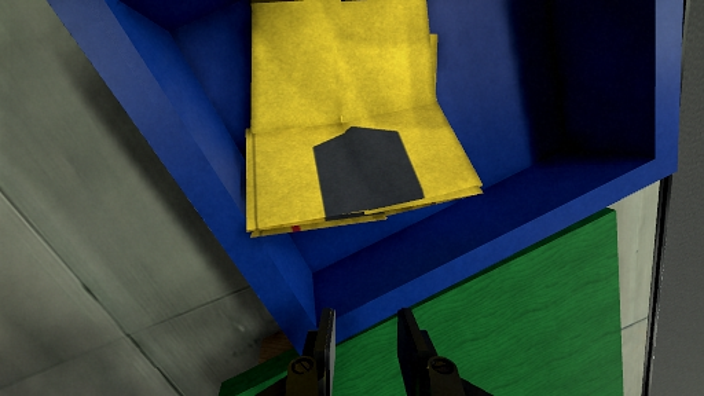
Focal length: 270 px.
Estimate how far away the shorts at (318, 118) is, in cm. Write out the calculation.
True size: about 14.9 cm
Edge pixels: (250, 118), (446, 118)
Size in pixels = 446 - 250 = 196 px
Distance = focal length * true size / size in pixels = 270 * 14.9 / 196 = 20.5 cm
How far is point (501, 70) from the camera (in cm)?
24.4
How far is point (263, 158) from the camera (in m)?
0.187
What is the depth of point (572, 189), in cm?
22.2
